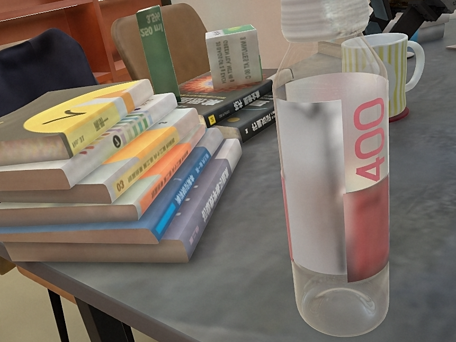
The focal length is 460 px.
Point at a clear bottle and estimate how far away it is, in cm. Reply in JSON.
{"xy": [322, 192], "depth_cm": 23.2}
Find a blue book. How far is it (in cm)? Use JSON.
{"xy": [193, 166], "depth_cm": 47.1}
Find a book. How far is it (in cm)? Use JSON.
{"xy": [141, 190], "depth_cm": 39.1}
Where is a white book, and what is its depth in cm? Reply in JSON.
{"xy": [7, 181], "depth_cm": 39.6}
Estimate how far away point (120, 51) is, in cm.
127.1
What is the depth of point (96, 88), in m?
0.559
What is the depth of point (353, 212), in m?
0.234
